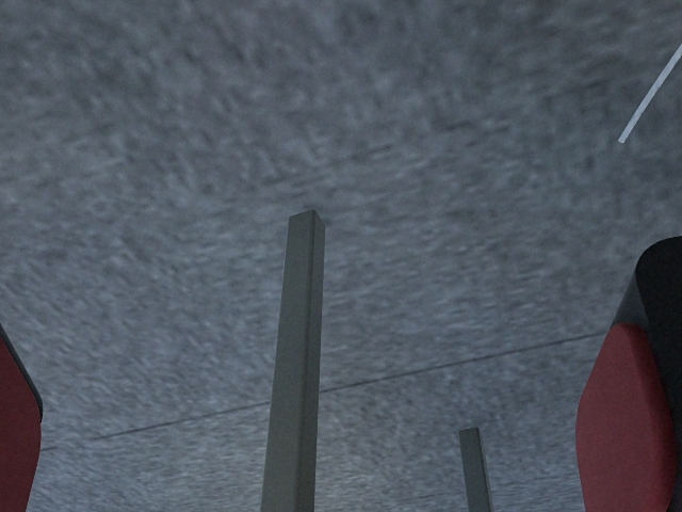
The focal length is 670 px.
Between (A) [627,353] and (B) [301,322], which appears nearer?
(A) [627,353]

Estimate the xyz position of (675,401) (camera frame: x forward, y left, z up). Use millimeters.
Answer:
(87, -44, -19)

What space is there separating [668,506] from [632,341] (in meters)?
0.022

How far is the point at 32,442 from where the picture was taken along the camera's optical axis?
0.389 feet

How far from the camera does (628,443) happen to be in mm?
95

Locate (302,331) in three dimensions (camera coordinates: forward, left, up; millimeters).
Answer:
(805, 47, -91)

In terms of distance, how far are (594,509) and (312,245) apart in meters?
0.806

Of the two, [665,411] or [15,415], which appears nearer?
[665,411]

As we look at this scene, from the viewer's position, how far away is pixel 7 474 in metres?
0.108

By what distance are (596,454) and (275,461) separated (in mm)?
622

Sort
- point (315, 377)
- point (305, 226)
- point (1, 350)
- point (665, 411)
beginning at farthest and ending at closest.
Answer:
1. point (305, 226)
2. point (315, 377)
3. point (1, 350)
4. point (665, 411)

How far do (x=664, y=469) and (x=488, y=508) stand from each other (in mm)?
1277

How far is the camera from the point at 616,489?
0.099m

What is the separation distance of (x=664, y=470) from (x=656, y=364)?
0.049ft

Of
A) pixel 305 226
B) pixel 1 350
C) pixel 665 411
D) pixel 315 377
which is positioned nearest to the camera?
pixel 665 411

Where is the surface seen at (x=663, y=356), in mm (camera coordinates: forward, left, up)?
(92, -45, -14)

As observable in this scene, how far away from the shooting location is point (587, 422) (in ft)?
0.377

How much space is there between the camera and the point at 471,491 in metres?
1.291

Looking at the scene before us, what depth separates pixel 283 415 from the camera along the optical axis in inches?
28.74

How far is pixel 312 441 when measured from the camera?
28.64 inches

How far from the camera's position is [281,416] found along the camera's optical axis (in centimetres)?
73.0
